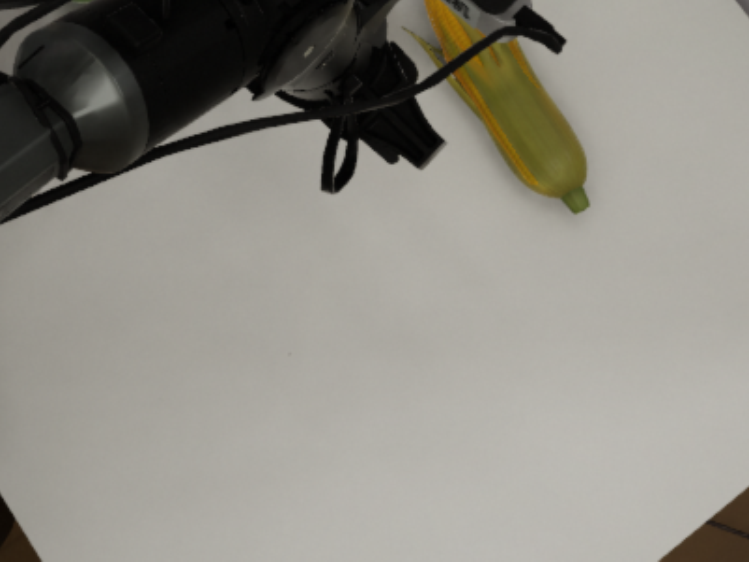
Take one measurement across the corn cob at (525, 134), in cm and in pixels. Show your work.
Real span: about 4.9 cm
Edges: (500, 153), (560, 111)
Span in the image = sqrt((560 - 500)^2 + (153 - 111)^2) = 73 px
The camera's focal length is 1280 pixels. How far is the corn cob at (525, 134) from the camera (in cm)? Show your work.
Depth = focal length * real span / span in the image = 1280 * 4.9 / 73 = 85.9 cm
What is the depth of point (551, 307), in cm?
86.1
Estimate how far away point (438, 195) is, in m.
0.873
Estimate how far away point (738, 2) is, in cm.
95.8
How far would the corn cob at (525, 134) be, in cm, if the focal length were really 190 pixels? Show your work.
Depth = focal length * real span / span in the image = 190 * 4.9 / 73 = 12.8 cm
